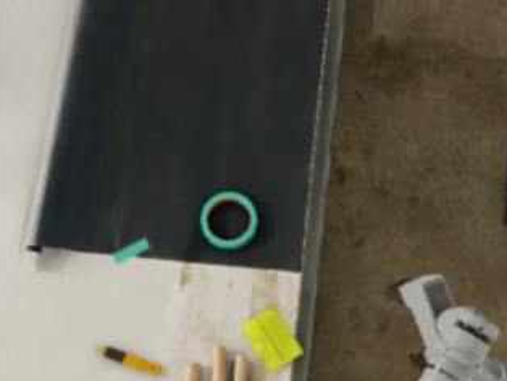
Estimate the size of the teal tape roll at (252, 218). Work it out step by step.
True size ≈ 9.7 cm
Edges: (228, 192), (228, 248)
Size in the image = 248 - 192 = 56 px
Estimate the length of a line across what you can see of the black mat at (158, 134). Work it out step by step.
True size ≈ 45.8 cm
Edges: (48, 132), (314, 137)
Size in the image = √((314 - 48)² + (137 - 132)²) = 266 px
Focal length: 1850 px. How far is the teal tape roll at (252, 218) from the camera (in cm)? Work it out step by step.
Depth = focal length × true size / size in the image = 1850 × 9.7 / 56 = 320.4 cm
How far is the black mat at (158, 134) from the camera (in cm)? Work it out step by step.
Depth = focal length × true size / size in the image = 1850 × 45.8 / 266 = 318.5 cm
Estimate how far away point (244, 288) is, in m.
3.146
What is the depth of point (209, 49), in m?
3.224
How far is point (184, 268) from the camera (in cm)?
315.7
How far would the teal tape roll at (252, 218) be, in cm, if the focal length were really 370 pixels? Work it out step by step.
Depth = focal length × true size / size in the image = 370 × 9.7 / 56 = 64.1 cm
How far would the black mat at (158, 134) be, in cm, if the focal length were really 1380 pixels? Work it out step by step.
Depth = focal length × true size / size in the image = 1380 × 45.8 / 266 = 237.6 cm
